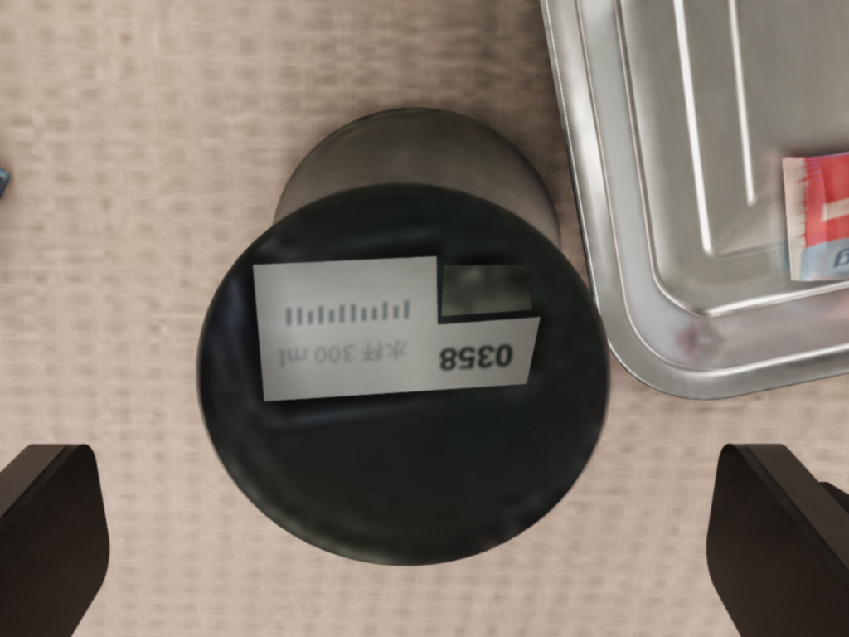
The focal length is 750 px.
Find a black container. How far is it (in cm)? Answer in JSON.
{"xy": [477, 340], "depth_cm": 14.1}
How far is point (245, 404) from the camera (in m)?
0.15
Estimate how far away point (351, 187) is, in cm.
13.9
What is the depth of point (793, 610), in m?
0.08
